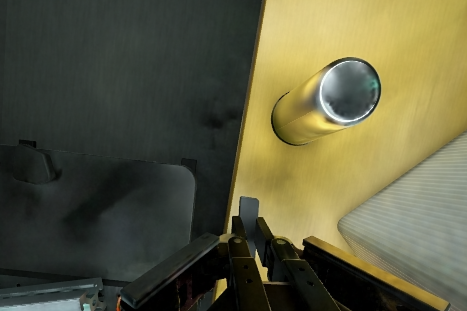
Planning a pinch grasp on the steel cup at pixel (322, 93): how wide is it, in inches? 2.0 in
